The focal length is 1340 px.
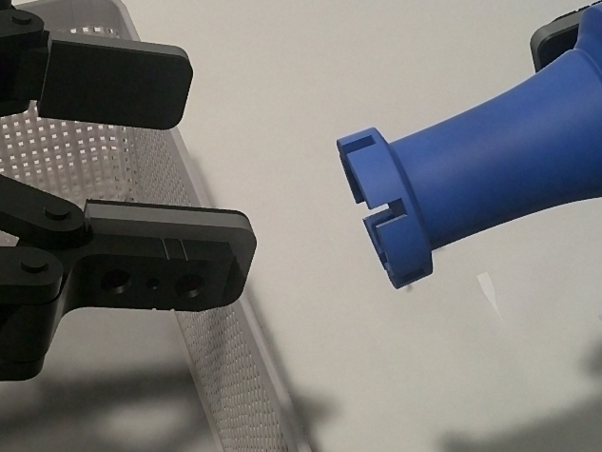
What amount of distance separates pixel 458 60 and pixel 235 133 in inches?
5.33

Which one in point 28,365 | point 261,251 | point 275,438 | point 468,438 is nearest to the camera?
point 28,365

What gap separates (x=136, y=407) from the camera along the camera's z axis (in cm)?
55.0

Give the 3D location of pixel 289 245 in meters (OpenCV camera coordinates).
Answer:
(-0.005, 0.009, 0.629)

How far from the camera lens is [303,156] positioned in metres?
0.685

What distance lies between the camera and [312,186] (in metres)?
0.665

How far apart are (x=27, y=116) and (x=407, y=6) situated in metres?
0.283

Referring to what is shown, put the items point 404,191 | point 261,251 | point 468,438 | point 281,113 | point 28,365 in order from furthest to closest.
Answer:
point 281,113, point 261,251, point 468,438, point 404,191, point 28,365

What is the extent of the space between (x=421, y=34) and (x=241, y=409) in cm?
36.9

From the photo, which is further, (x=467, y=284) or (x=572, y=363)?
(x=467, y=284)

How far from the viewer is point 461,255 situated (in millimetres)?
613

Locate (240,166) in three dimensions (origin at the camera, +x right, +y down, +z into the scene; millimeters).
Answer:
(-31, -31, 683)

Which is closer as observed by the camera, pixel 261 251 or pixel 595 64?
pixel 595 64

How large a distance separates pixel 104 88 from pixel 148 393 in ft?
0.774

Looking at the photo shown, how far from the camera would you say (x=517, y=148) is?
0.331 m

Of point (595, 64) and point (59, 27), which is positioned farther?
point (59, 27)

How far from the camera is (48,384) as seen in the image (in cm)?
56.5

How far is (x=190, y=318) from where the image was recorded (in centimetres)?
54.4

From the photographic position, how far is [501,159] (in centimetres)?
33.1

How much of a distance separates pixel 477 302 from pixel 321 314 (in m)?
0.069

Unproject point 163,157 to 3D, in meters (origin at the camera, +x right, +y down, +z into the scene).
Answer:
(-0.055, -0.027, 0.530)

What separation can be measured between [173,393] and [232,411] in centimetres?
8.3

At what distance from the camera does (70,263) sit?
0.878 ft
